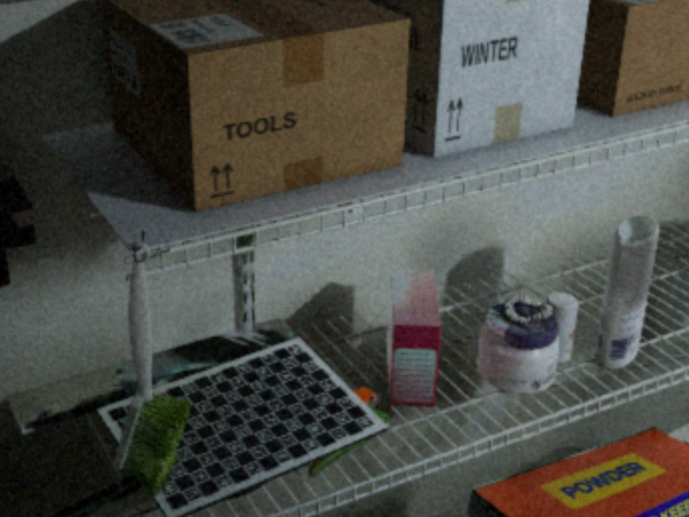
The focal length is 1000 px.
- the large white bottle at <633, 271> distance from viewpoint: 1.38 m.
- depth at the point at <613, 211>: 1.78 m.
- depth of the point at <181, 499>: 1.12 m.
- range the point at <327, 159> to the large white bottle at <633, 271>: 0.53 m.
- measured depth of the point at <343, 311>: 1.56 m.
- the point at <613, 211> ↔ the point at <343, 311> distance: 0.54 m.
